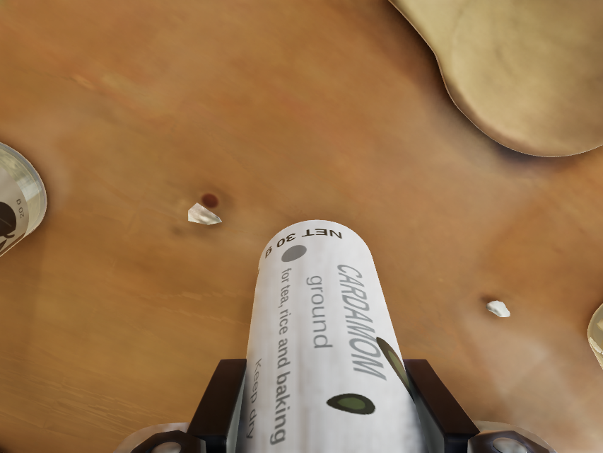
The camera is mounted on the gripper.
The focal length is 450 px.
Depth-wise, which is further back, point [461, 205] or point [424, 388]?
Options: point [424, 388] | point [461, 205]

point [461, 205]

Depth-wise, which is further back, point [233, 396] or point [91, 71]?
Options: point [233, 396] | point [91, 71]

point [91, 71]

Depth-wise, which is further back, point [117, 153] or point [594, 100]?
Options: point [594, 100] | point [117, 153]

point [117, 153]

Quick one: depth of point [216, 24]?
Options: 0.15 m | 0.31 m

0.15 m

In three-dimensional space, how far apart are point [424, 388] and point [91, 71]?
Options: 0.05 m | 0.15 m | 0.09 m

0.15 m

